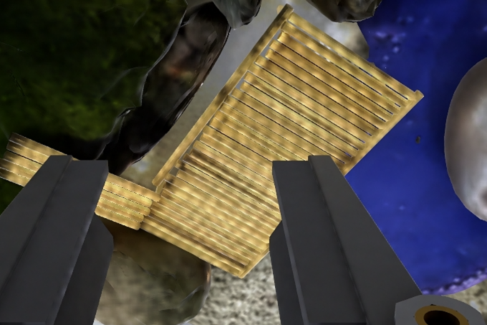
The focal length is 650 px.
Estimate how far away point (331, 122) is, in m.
0.22
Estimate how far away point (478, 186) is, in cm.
23.6
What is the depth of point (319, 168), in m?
0.13
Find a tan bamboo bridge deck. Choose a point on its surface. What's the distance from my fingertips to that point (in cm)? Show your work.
Where the fingertips would meet: pixel (190, 206), depth ≈ 13.9 cm
Tan bamboo bridge deck: pixel (213, 219), depth ≈ 24.1 cm
Ahead = object depth - fingertip depth = 24.1 - 13.9 = 10.2 cm
Right of the fingertips ≈ 0.5 cm
Down from the fingertips ≈ 1.0 cm
Distance = √(ahead² + right² + down²) = √(10.2² + 0.5² + 1.0²) = 10.3 cm
